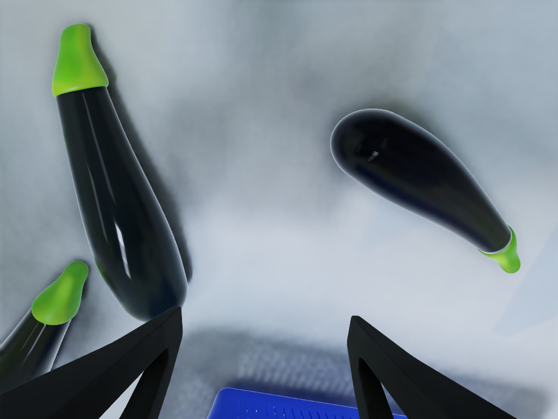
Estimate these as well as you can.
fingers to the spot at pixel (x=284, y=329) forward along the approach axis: 0.095 metres.
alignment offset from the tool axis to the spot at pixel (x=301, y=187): Right: 0.020 metres and up: 0.029 metres.
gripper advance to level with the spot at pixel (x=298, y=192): 0.095 metres.
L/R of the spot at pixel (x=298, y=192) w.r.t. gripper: Right.
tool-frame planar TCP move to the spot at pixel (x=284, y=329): Right: 0.009 metres and down: 0.090 metres.
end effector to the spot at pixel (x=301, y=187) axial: 0.095 metres.
